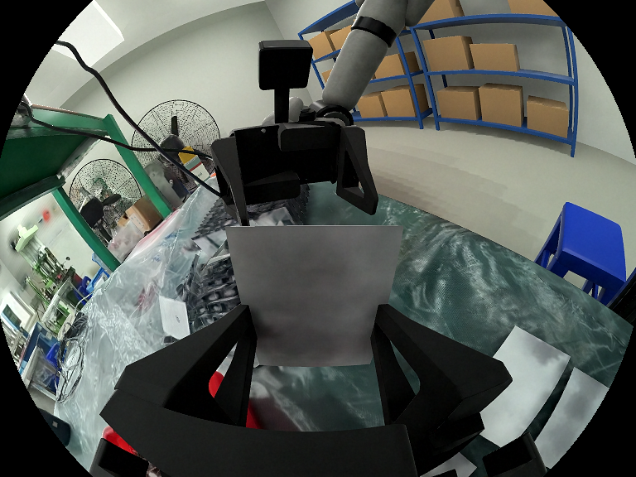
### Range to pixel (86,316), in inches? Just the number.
18.2

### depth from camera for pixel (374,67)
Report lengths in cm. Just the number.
24.1

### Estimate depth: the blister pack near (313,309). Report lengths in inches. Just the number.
3.8

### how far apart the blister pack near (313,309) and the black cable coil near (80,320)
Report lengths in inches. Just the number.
38.2

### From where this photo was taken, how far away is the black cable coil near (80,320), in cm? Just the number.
45.2

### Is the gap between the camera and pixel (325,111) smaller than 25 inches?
yes

